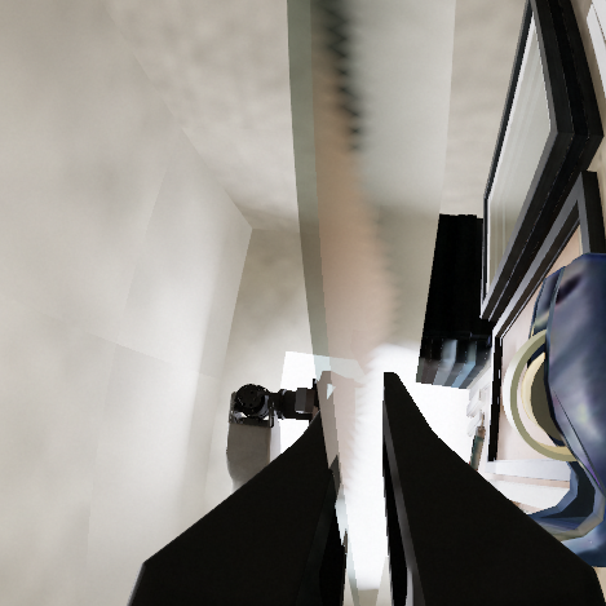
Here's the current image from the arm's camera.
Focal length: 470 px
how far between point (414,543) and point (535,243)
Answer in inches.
25.9 inches
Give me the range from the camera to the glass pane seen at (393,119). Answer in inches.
3.2 inches
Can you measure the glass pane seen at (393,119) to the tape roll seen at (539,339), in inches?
8.2 inches
